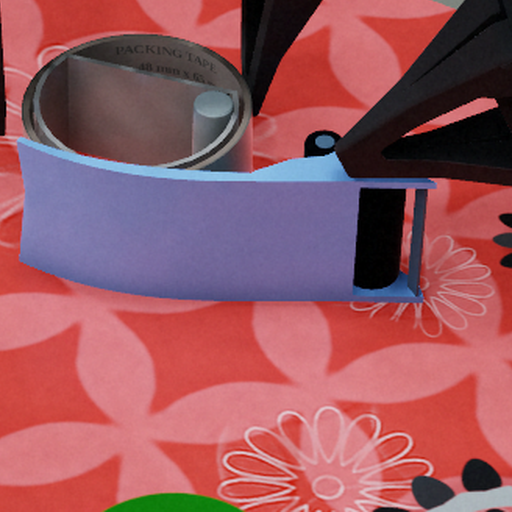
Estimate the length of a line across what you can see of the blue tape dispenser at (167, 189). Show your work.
Real size ≈ 14.6 cm
Endpoints: (18, 156), (422, 246)
Apparent size = √((422 − 18)² + (246 − 156)²) = 414 px
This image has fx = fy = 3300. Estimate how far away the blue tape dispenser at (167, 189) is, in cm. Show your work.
Distance = focal length × real size ÷ apparent size = 3300 × 14.6 ÷ 414 = 116.4 cm
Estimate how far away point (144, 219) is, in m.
1.153
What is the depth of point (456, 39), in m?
1.117
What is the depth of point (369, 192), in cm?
114.9
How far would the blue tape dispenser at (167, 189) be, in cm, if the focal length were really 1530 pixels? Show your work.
Distance = focal length × real size ÷ apparent size = 1530 × 14.6 ÷ 414 = 54.0 cm
